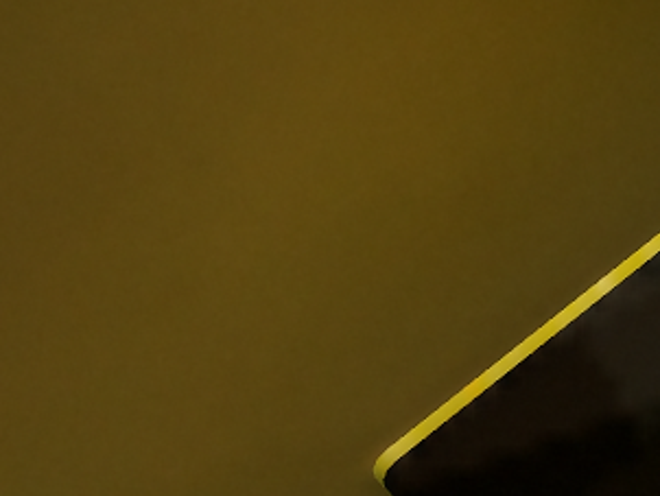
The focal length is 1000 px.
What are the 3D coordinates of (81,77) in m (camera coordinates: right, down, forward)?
(-0.022, -0.015, 0.091)

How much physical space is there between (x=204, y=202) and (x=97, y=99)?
1.6 centimetres

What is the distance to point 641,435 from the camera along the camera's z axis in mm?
166

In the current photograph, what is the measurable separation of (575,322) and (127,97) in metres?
0.07

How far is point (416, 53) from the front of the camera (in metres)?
0.11

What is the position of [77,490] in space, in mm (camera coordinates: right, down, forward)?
(-29, 28, 117)

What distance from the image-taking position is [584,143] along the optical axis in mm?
124

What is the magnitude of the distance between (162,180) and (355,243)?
0.084ft

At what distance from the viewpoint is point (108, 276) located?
103 mm

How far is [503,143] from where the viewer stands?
118 millimetres

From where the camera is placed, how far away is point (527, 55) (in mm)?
113

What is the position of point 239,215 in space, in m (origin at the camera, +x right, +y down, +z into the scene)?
(-0.009, -0.003, 0.106)

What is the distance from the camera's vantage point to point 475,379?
14.0 centimetres

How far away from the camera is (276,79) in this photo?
0.327 feet

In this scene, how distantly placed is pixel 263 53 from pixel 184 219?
0.02m

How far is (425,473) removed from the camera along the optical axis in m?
0.14
